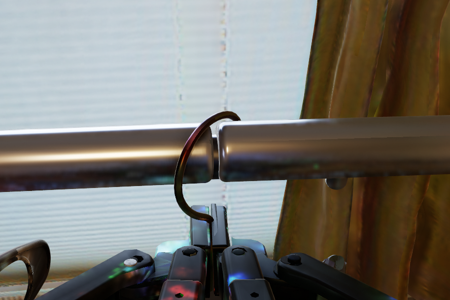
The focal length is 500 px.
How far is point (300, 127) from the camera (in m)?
0.178
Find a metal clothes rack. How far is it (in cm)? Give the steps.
Position in the image: (386, 150)
Edge pixels: (315, 118), (316, 179)
Size in pixels = √((316 - 315)² + (179 - 118)²) = 61 px
True size ≈ 2.2 cm
Depth = focal length · true size / size in pixels = 500 · 2.2 / 61 = 18.0 cm
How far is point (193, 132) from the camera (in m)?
0.170
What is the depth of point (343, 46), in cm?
92.9
